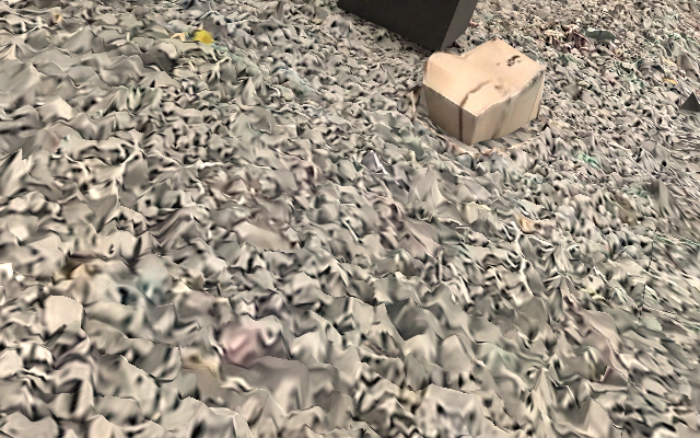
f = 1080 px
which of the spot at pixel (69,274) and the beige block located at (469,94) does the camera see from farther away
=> The beige block located at (469,94).
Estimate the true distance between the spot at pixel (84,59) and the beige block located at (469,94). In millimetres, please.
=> 395 mm.
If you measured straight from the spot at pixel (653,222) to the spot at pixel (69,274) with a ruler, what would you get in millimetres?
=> 613 mm.
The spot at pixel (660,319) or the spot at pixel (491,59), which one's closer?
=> The spot at pixel (660,319).
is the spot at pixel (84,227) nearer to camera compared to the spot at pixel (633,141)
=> Yes.
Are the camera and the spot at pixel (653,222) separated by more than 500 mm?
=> Yes.
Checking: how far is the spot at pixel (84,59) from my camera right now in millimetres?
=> 933 mm.
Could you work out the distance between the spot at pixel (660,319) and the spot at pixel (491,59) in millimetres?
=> 406 mm.
